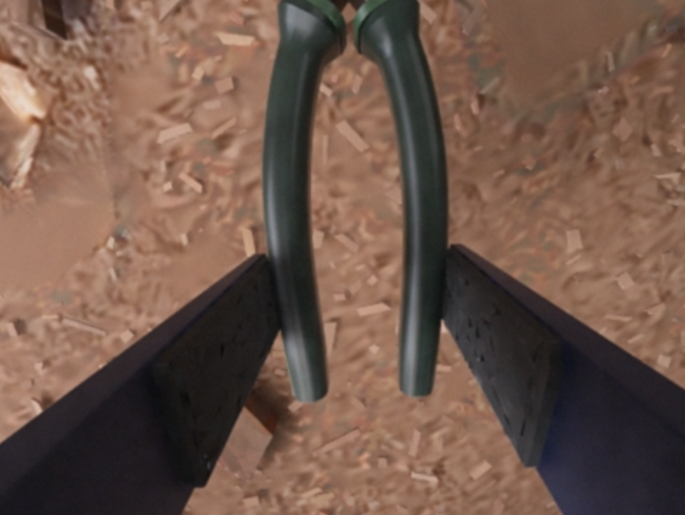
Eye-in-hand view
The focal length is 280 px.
Input: What's the z-distance of the green handled pliers at (386, 3) from the camera? Give it in cm. No need to be exact. Digits only.
Output: 7
Input: Is the surface at (228, 286) set back farther from the camera than the surface at (22, 29)?
Output: No
Input: how far behind the surface at (22, 505), depth-wise, is the surface at (467, 309)? Give it in cm. No need to be exact. Digits only.
Output: 4
Input: Depth-wise, which is further back, the surface at (427, 355) or the surface at (625, 129)?
Output: surface at (625, 129)
Input: What distance is the surface at (437, 339) from the camera at? Give it in cm. No need to be exact. Digits only.
Output: 9
